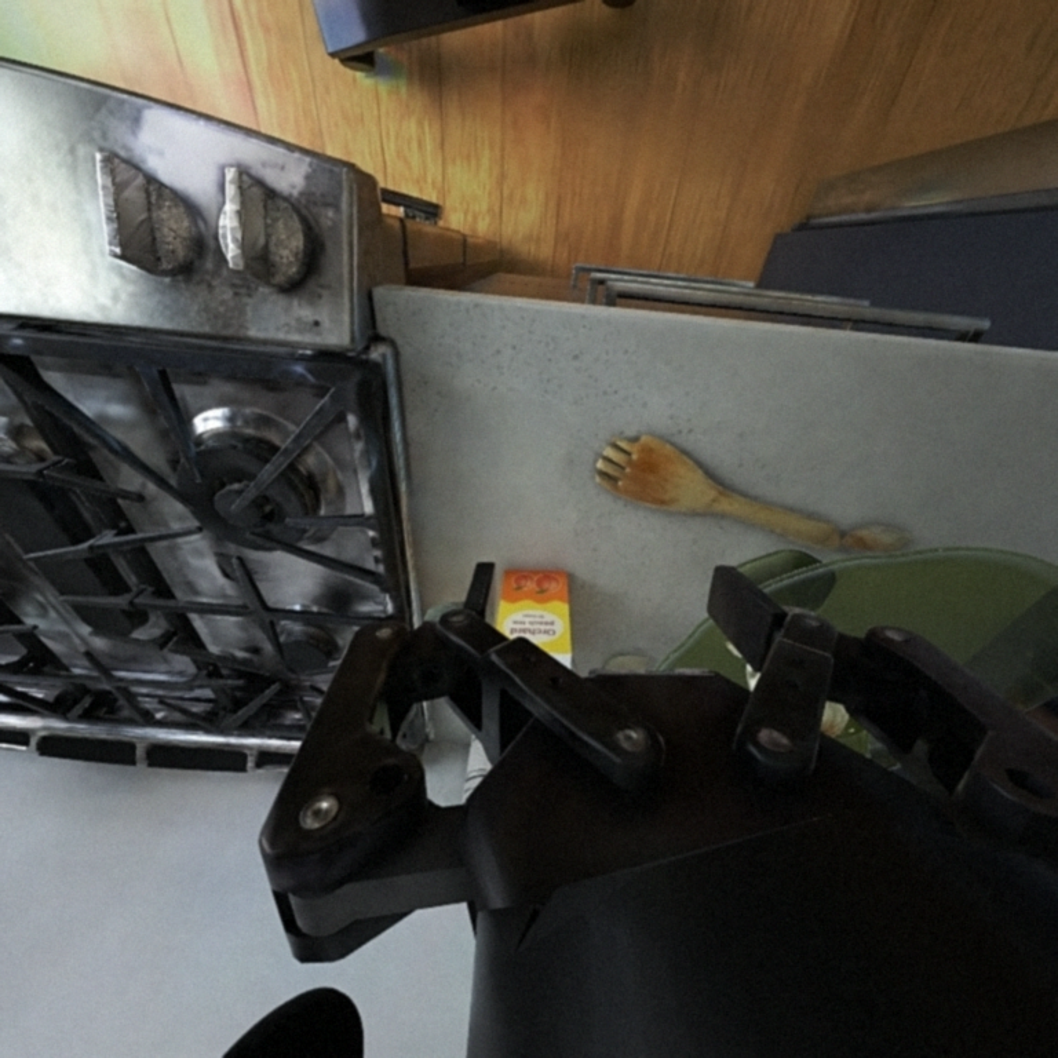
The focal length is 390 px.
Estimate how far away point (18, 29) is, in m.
0.81
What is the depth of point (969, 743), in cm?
8.1
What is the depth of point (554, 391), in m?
0.31
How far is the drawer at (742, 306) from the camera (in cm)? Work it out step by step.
True size ~ 33.1 cm
Opposite edges: (603, 292), (986, 331)
Size in the image = sqrt((986 - 603)**2 + (331 - 292)**2) = 385 px
Distance from the camera = focal length * true size / size in the image = 390 * 33.1 / 385 = 33.5 cm
